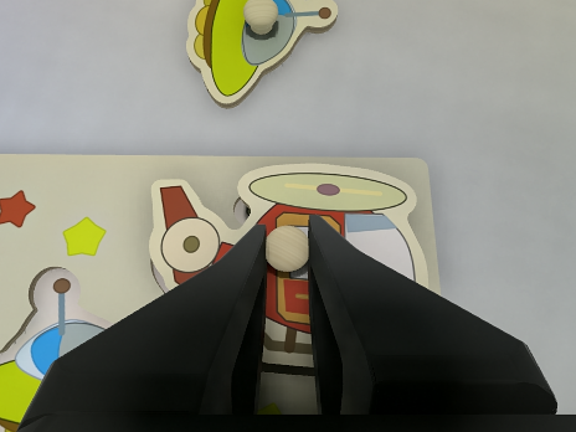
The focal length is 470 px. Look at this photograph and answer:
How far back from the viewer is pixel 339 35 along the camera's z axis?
0.18m

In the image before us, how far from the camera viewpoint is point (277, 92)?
170mm

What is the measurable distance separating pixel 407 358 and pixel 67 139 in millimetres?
151

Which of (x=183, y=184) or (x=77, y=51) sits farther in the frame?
(x=77, y=51)

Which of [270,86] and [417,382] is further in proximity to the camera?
[270,86]

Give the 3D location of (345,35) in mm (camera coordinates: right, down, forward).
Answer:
(22, -69, 178)

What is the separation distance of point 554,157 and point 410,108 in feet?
0.17

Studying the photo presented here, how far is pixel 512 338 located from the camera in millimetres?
54

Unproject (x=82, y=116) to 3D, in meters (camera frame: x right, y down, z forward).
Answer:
(-0.073, -0.036, 0.166)

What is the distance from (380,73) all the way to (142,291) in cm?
11.4

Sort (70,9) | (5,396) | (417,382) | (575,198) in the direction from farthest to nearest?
(70,9), (575,198), (5,396), (417,382)

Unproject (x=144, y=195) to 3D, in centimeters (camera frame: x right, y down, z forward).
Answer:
(-4.7, -0.7, 15.2)

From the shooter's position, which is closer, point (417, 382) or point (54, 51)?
point (417, 382)

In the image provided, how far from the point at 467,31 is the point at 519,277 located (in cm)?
9.5

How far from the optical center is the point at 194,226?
135mm

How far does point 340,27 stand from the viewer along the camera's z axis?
17.9cm

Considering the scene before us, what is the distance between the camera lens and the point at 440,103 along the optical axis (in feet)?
0.56

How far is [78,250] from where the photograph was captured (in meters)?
0.15

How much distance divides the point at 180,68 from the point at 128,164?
4.4cm

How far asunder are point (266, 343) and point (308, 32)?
0.12 meters

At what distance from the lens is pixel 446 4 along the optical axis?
0.601 feet

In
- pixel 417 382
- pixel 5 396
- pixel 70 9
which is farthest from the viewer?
pixel 70 9

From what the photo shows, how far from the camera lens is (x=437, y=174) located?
16.2 cm
